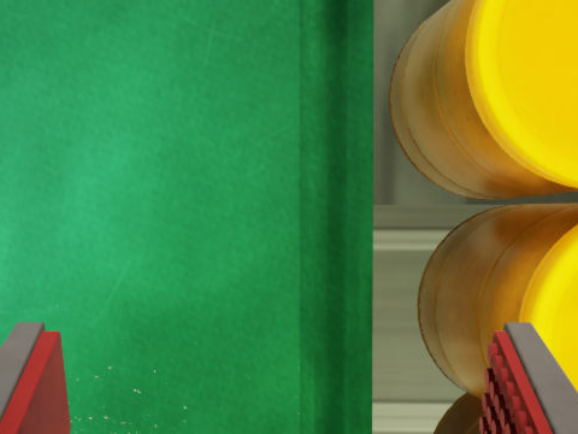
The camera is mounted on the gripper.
How far does the camera sit from point (568, 105), in m? Answer in JSON.
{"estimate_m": 0.185}
Check whether the distance from the camera to point (497, 362) is below 0.3 m. Answer in JSON.
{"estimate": true}
Out of point (334, 158) and point (543, 64), which is closer in? Answer in JSON.
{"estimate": "point (543, 64)"}
How far away from the viewer does point (49, 148) sit, in m? Answer in JSON.
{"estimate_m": 0.295}
Say which is nearer to the lens: point (292, 159) or point (546, 57). Answer in JSON.
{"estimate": "point (546, 57)"}
how far away is point (546, 57) from point (568, 105)
I need it in m. Answer in JSON.
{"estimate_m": 0.011}
